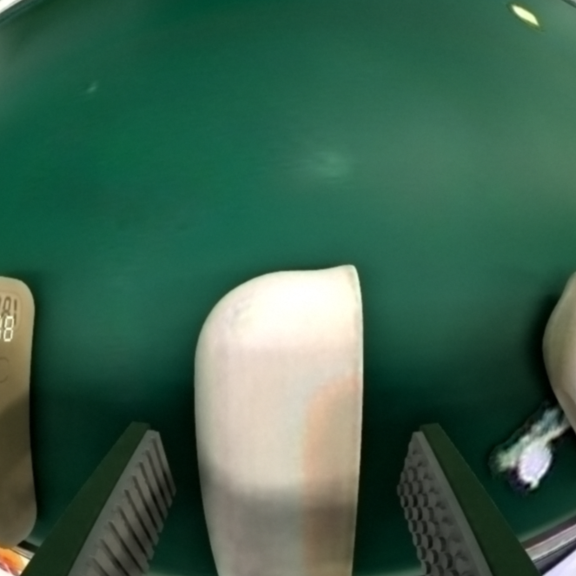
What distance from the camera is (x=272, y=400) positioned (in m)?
0.062

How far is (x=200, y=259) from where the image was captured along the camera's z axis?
0.330ft

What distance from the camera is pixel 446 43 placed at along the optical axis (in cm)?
11.0

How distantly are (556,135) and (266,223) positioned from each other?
14.4cm

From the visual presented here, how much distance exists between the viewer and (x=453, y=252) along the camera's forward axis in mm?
100

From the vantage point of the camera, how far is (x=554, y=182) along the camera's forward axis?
102 mm

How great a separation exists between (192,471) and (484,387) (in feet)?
0.341

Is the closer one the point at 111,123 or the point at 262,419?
the point at 262,419

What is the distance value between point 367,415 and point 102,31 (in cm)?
21.7

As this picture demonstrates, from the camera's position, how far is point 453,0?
11.5cm

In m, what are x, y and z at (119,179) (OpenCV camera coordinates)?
(-0.062, -0.040, 0.104)

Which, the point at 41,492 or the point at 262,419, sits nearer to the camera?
the point at 262,419

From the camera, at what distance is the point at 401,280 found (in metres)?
0.099

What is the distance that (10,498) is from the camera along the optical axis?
74 mm

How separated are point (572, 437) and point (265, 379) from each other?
0.454 ft

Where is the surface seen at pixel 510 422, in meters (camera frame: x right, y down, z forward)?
(0.082, 0.049, 0.093)

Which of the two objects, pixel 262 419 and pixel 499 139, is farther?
pixel 499 139
